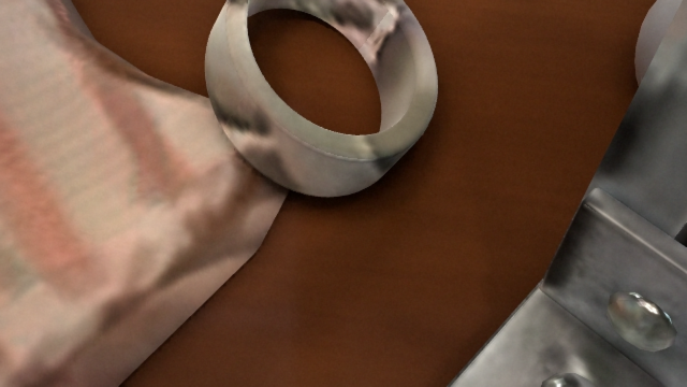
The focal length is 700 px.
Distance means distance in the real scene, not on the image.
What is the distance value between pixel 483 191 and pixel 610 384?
0.086 metres

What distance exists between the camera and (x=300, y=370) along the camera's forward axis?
0.596 feet

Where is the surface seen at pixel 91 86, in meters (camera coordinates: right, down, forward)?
(-0.079, -0.034, 0.220)

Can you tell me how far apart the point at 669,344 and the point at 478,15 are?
0.522 feet

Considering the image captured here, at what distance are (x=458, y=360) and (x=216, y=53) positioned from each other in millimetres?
114

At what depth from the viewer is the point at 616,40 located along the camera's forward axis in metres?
0.243

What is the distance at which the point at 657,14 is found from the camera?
206 millimetres

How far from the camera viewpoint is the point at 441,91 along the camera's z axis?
0.233 metres

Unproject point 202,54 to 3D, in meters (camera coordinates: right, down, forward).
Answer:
(-0.049, -0.049, 0.245)

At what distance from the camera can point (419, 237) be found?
0.664 feet

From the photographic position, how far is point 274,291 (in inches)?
7.64

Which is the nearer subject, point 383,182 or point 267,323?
point 267,323

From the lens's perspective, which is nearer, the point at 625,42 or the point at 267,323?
the point at 267,323

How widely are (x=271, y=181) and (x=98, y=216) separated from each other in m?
0.049

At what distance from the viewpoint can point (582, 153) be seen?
0.217 m

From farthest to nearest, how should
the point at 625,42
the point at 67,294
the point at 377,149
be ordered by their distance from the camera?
the point at 625,42, the point at 377,149, the point at 67,294

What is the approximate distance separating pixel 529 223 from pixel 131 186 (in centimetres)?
11.4

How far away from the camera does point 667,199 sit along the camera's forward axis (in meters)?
0.109

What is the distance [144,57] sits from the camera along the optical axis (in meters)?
0.245

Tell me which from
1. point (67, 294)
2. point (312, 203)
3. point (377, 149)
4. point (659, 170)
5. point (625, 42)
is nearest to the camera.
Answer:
point (659, 170)

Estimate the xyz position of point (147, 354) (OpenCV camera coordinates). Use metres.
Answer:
(-0.051, 0.042, 0.183)

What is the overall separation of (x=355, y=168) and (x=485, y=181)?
4.6 cm

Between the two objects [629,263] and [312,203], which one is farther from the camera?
[312,203]
